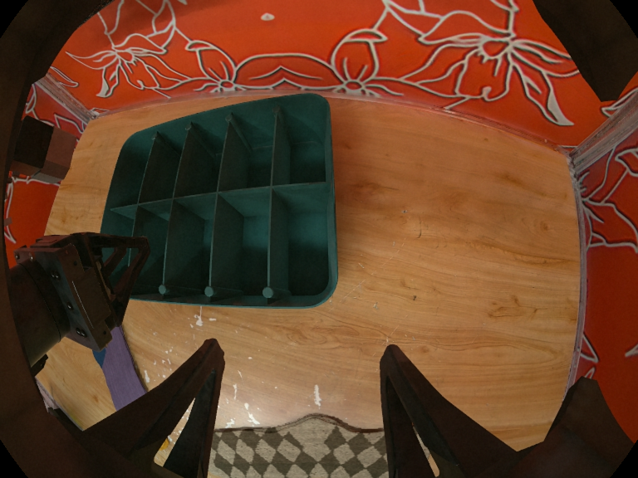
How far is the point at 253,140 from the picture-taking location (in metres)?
0.333

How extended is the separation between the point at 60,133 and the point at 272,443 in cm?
36.9

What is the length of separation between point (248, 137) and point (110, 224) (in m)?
0.227

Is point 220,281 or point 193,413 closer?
point 193,413

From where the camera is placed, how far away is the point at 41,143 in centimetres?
8.4

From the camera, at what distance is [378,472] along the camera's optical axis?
0.223m

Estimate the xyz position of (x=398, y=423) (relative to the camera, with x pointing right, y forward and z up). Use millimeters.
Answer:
(30, 78, -70)

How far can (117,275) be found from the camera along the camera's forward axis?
0.276 metres

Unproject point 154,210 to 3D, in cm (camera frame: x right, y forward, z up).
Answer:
(-21.0, 28.6, 3.7)

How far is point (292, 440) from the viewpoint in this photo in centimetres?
24.7

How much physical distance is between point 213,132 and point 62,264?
276mm

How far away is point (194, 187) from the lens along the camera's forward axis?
0.305m

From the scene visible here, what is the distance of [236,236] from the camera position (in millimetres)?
298

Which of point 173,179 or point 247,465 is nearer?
point 247,465

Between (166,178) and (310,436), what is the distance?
39.1cm

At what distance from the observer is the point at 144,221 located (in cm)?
27.7

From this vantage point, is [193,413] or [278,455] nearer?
[193,413]
